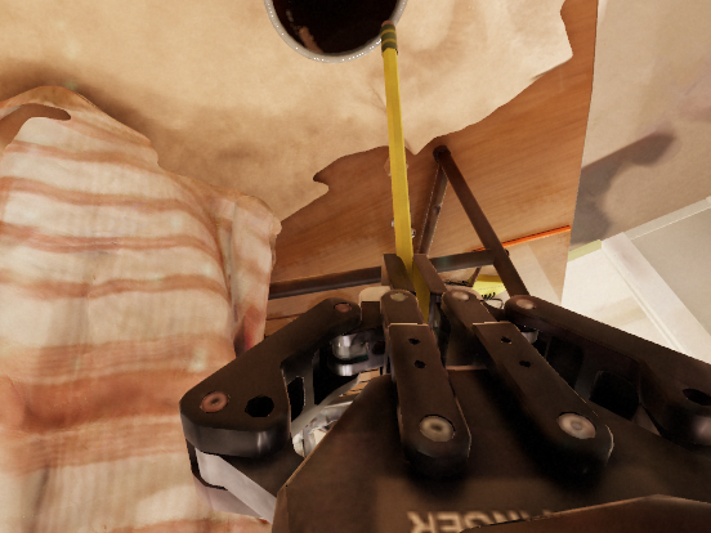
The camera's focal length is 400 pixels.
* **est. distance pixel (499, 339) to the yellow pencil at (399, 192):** 86 millimetres
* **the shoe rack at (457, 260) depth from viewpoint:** 320 millimetres
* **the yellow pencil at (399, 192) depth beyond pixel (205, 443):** 88 millimetres
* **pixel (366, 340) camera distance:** 122 millimetres
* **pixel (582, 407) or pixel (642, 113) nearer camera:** Pixel (582, 407)
